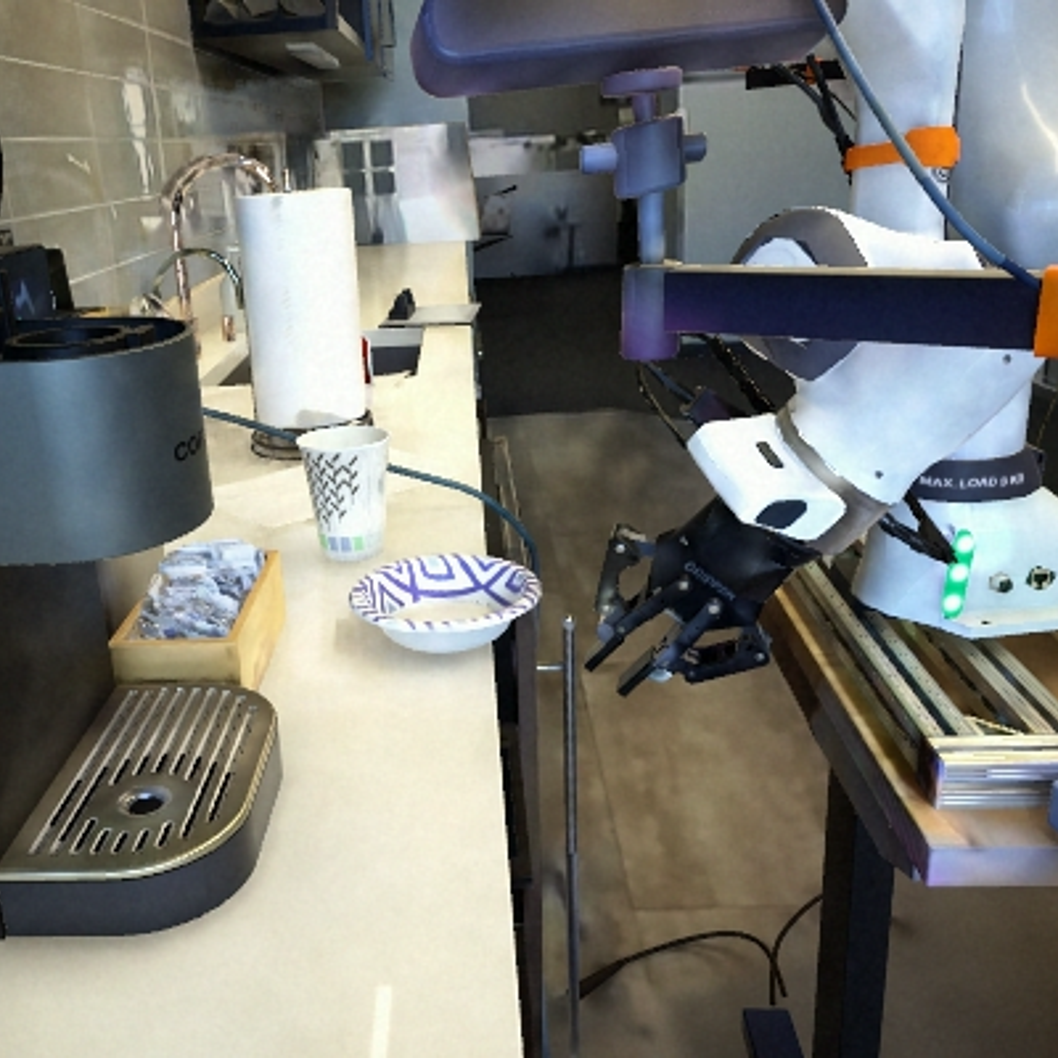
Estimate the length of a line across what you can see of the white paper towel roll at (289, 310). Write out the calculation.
Real size ≈ 14.1 cm
Edge pixels: (246, 314), (359, 304)
Size in the image = √((359 − 246)² + (314 − 304)²) = 113 px
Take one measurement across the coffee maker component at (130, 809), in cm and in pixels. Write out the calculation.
Real size ≈ 13.0 cm
Edge pixels: (34, 809), (271, 809)
Size in the image = 271 − 34 = 237 px
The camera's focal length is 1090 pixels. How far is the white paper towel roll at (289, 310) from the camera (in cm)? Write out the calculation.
Depth = focal length × real size ÷ size in the image = 1090 × 14.1 ÷ 113 = 136.0 cm
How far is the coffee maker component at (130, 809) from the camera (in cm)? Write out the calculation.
Depth = focal length × real size ÷ size in the image = 1090 × 13.0 ÷ 237 = 59.8 cm
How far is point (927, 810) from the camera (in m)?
0.763
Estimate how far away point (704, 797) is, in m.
2.127
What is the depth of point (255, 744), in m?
0.642
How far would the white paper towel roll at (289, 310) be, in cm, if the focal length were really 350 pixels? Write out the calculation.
Depth = focal length × real size ÷ size in the image = 350 × 14.1 ÷ 113 = 43.7 cm
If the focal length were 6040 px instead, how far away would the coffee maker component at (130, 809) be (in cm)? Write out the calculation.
Depth = focal length × real size ÷ size in the image = 6040 × 13.0 ÷ 237 = 331.3 cm
